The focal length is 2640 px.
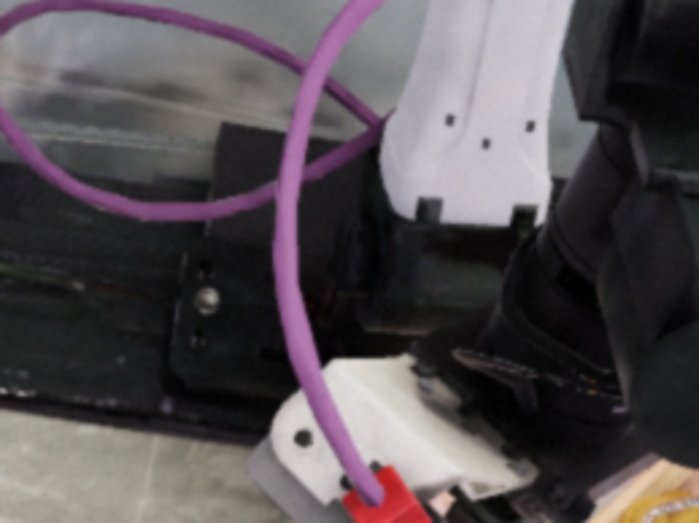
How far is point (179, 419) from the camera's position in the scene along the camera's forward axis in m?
1.193

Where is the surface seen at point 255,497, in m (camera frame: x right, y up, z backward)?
(-0.042, -0.105, -1.182)

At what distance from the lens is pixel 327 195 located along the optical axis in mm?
1238

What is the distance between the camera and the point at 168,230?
1237 mm

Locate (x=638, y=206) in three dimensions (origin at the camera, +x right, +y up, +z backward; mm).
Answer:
(82, 16, -756)

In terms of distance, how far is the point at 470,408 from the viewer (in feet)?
2.699

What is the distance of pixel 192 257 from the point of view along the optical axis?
1.201 m

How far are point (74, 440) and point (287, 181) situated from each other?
473 millimetres

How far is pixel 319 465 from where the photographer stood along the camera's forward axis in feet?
2.567

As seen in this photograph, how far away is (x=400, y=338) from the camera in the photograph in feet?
3.747

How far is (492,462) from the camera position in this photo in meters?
0.801

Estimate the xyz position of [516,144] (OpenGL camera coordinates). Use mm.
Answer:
(66, 46, -1045)

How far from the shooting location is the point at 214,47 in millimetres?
1298
